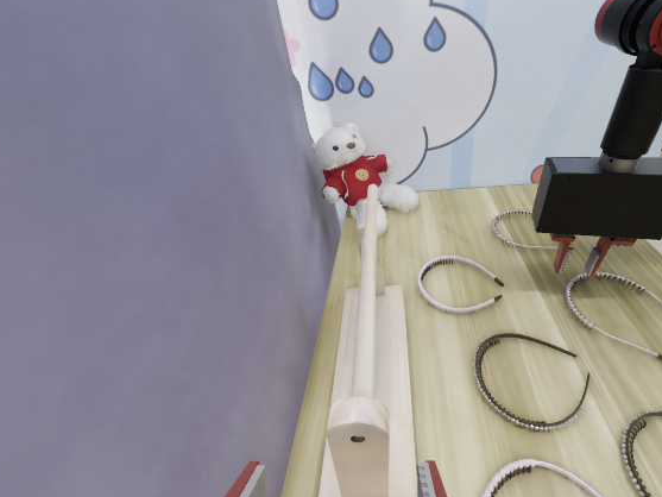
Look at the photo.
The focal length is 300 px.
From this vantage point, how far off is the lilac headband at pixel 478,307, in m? 0.449 m
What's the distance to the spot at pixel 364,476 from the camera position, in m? 0.174 m
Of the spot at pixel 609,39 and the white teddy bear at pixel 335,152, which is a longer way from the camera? the white teddy bear at pixel 335,152
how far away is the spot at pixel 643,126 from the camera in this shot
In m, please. 0.240 m
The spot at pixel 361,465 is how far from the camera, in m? 0.166 m
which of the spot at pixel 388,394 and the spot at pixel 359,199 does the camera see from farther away the spot at pixel 359,199
